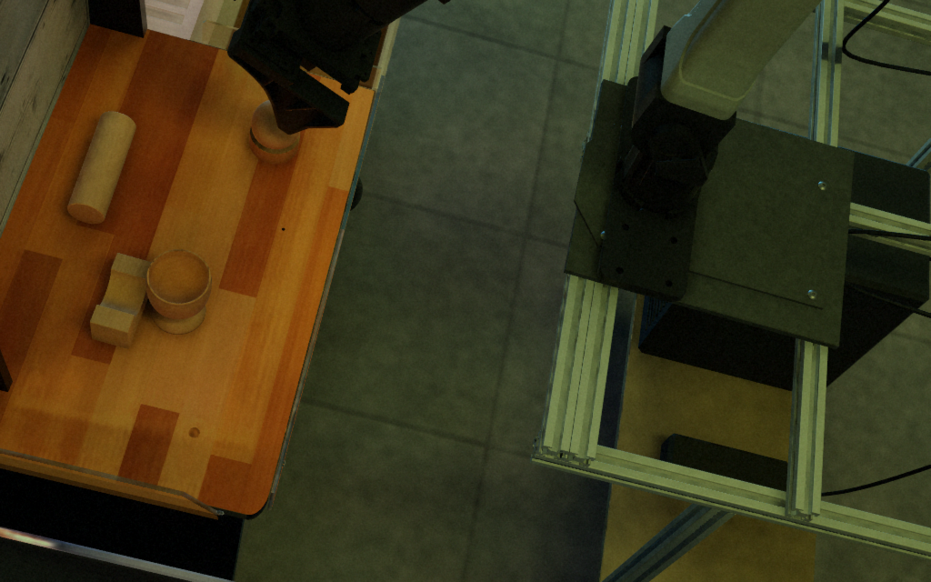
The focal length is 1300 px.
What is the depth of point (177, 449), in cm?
95.4
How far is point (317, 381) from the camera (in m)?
1.582
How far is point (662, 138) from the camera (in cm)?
93.7
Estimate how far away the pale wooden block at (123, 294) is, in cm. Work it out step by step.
Actual size ≈ 6.7 cm
Edge pixels: (106, 342), (138, 258)
Size in the image = √((138 - 106)² + (342 - 258)²) = 90 px
Distance from the camera = focal length · actual size / size in the image = 1300 · 6.7 / 90 = 96.8 cm
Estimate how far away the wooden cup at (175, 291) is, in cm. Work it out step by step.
Actual size ≈ 4.6 cm
Edge pixels: (146, 291), (210, 291)
Size in the image = 210 - 146 = 64 px
Distance from the camera = focal length · actual size / size in the image = 1300 · 4.6 / 64 = 93.4 cm
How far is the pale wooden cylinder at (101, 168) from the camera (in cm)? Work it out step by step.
Actual size ≈ 9.3 cm
Edge pixels: (82, 221), (121, 113)
Size in the image = √((121 - 82)² + (221 - 113)²) = 115 px
Distance from the camera = focal length · actual size / size in the image = 1300 · 9.3 / 115 = 105.1 cm
